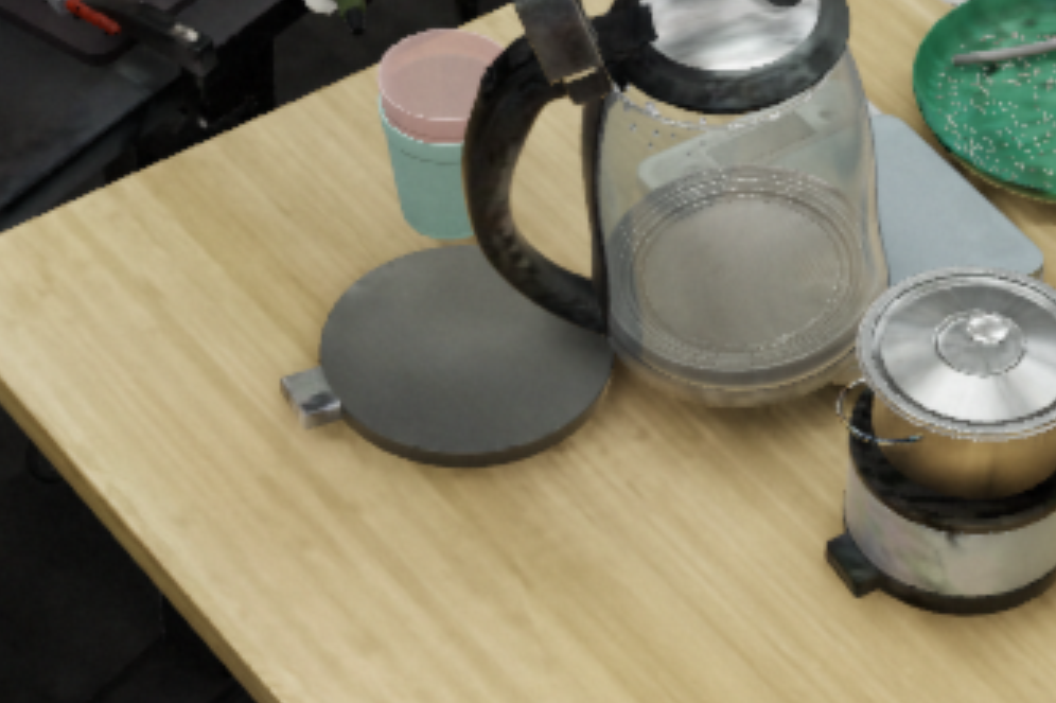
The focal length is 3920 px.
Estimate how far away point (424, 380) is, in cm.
209.4
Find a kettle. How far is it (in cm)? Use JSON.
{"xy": [745, 179], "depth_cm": 197.4}
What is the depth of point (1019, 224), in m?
2.225
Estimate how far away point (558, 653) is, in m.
1.969
